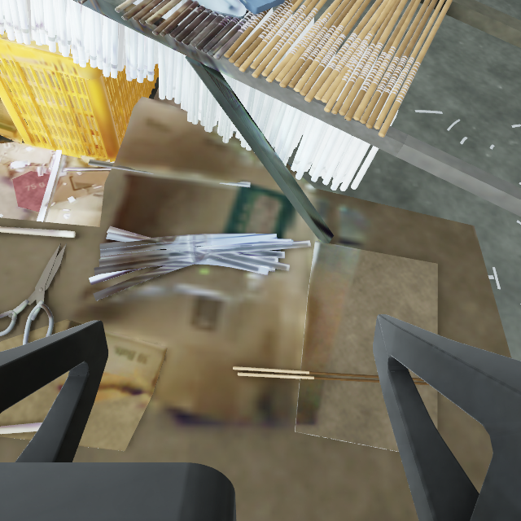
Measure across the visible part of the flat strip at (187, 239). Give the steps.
Real size ≈ 33.4 cm
Opposite edges: (100, 244), (276, 234)
Apparent size = √((276 - 100)² + (244 - 234)²) = 176 px
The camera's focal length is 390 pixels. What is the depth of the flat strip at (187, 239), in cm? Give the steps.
Distance from the camera = focal length · real size / apparent size = 390 · 33.4 / 176 = 74.0 cm
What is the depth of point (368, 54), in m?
0.623
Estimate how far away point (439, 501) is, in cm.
9.1
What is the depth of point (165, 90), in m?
0.805
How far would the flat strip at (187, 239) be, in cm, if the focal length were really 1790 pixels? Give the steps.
Distance from the camera = focal length · real size / apparent size = 1790 · 33.4 / 176 = 339.7 cm
